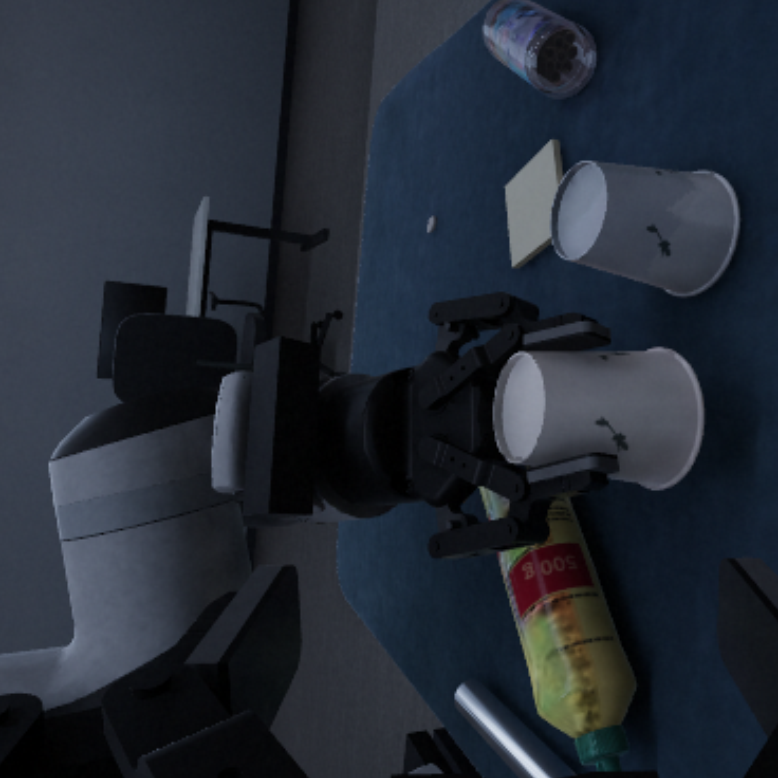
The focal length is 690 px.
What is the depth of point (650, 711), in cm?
40.8
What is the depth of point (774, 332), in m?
0.349
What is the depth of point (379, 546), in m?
0.849
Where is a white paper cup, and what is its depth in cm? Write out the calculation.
Pixel: (618, 413)
Endpoints: (493, 418), (704, 418)
Apparent size = 704 − 493 = 211 px
Actual size ≈ 10.3 cm
Distance = focal length × actual size ÷ apparent size = 690 × 10.3 ÷ 211 = 33.7 cm
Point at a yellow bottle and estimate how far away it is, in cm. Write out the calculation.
Pixel: (561, 652)
Endpoints: (520, 634), (606, 606)
Apparent size = √((606 − 520)² + (634 − 606)²) = 90 px
Actual size ≈ 5.6 cm
Distance = focal length × actual size ÷ apparent size = 690 × 5.6 ÷ 90 = 42.9 cm
